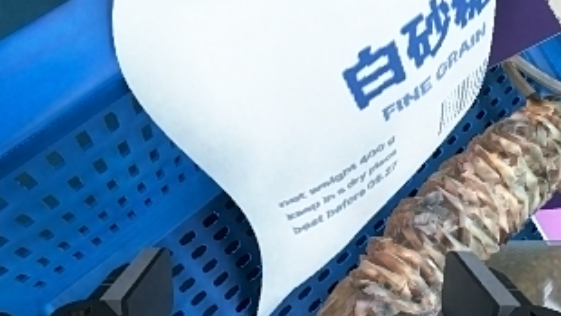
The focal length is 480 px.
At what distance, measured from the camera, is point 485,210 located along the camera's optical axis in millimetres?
190

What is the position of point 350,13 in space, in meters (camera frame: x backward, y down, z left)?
(-0.115, -0.032, -0.016)

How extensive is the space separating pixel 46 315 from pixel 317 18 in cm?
14.5

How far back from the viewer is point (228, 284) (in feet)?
0.646

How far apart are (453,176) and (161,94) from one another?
0.143 m

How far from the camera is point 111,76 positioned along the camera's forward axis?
0.102 meters

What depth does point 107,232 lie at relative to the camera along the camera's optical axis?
0.170 metres

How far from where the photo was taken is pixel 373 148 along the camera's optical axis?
14.2cm

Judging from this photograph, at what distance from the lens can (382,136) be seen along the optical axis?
0.462ft

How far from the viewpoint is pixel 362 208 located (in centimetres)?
16.0

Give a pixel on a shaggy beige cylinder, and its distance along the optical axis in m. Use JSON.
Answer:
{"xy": [444, 215], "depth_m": 0.189}

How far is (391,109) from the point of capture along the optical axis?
136 millimetres

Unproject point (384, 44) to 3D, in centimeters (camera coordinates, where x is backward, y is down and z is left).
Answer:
(-12.2, -2.7, -2.6)
